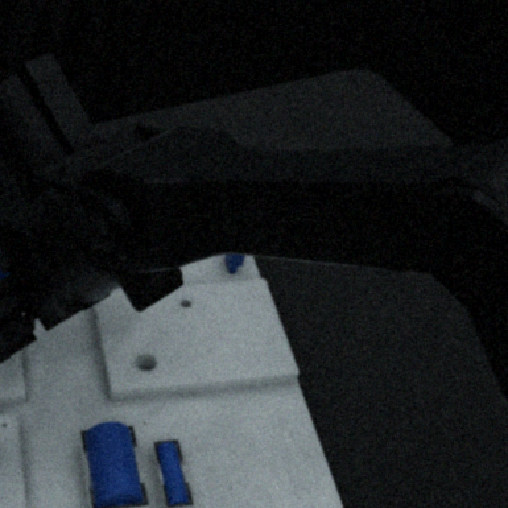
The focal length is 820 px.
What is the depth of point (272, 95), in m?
0.920
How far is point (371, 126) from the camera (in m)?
0.896
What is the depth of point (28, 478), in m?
0.586
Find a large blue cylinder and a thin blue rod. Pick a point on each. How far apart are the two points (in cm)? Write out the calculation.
Large blue cylinder: pixel (104, 445), depth ≈ 56.9 cm
Thin blue rod: pixel (176, 490), depth ≈ 57.1 cm
Offset across the image ≈ 5.9 cm
Depth offset = 57.1 − 56.9 = 0.2 cm
Straight-line distance = √(offset across the image² + depth offset²) = √(5.9² + 0.2²) = 5.9 cm
